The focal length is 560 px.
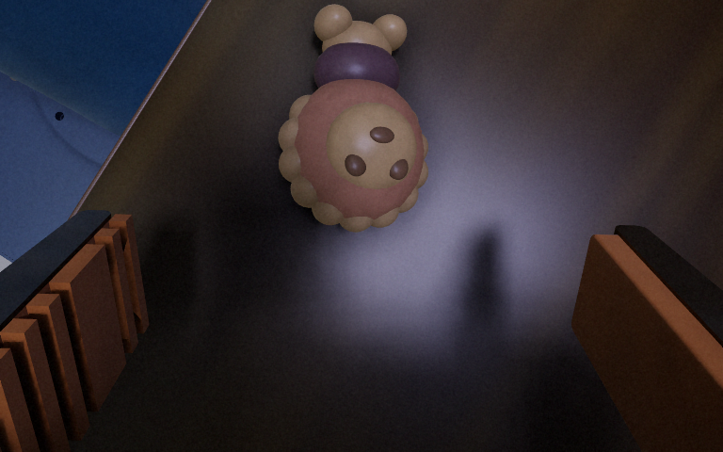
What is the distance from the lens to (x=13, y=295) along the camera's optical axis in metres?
0.052

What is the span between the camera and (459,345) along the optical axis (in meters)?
0.117

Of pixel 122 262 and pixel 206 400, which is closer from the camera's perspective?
pixel 122 262

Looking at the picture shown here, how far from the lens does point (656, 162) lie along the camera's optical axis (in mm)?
118

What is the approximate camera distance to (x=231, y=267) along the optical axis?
0.117 m

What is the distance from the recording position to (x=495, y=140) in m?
0.118

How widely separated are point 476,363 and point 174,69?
8.8 centimetres

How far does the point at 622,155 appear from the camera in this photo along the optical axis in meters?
0.118

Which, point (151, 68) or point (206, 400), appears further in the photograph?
point (151, 68)

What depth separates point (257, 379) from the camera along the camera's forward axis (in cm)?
11.6

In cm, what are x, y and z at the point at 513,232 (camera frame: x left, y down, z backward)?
(-3.2, 0.1, -11.7)

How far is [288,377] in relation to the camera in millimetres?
116

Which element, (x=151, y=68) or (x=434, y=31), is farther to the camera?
(x=151, y=68)

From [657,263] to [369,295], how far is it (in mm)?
64

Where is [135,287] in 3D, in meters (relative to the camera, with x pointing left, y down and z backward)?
(0.028, 0.008, -0.070)

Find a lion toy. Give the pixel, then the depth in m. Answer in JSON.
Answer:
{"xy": [364, 181], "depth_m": 0.097}

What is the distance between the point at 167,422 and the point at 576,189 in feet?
0.320

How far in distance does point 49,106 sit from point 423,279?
569 millimetres
